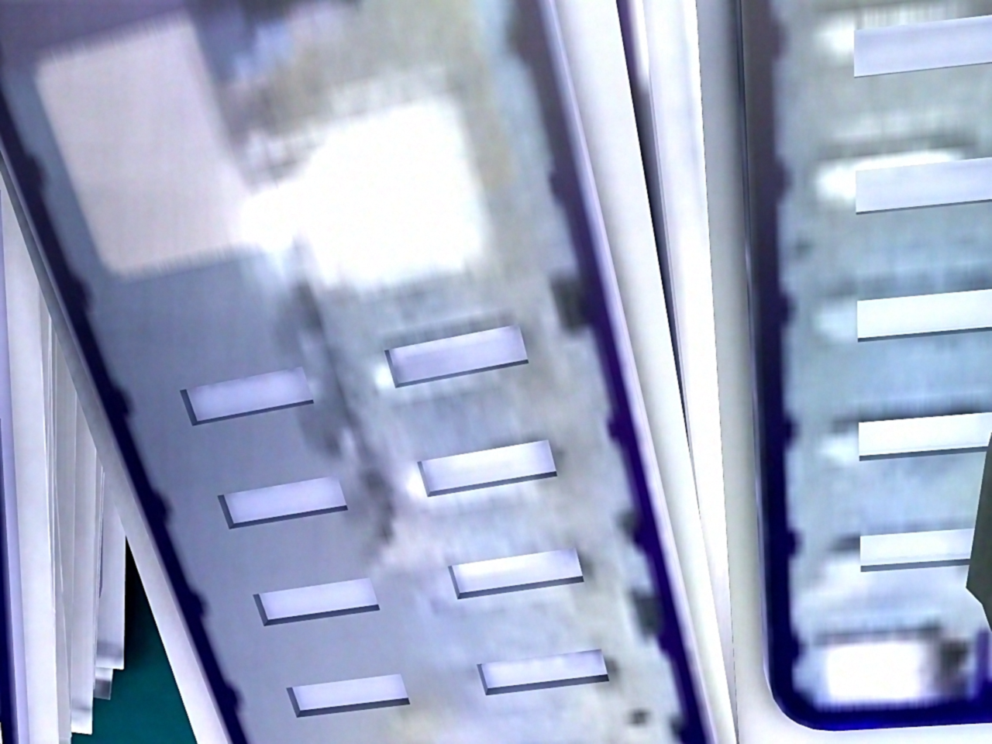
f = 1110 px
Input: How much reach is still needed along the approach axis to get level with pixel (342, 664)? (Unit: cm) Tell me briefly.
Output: Around 7.1 cm forward.
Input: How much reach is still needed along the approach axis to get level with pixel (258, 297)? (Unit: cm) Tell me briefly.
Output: Around 7.3 cm forward.
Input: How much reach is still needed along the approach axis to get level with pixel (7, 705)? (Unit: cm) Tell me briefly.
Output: Around 9.6 cm forward.
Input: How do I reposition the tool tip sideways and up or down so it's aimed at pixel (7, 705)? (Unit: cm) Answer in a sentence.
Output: It needs 7.9 cm left and 9.4 cm down.
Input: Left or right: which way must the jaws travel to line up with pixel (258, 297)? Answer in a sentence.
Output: I'd say left.
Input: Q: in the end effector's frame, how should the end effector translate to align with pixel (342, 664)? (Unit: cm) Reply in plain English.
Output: 1.5 cm left and 7.0 cm down to line up with pixel (342, 664).
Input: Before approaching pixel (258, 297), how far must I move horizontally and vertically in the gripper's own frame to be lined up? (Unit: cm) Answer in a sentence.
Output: The sideways and vertical offset from the gripper's axis to pixel (258, 297) is 2.4 cm left and 1.2 cm down.
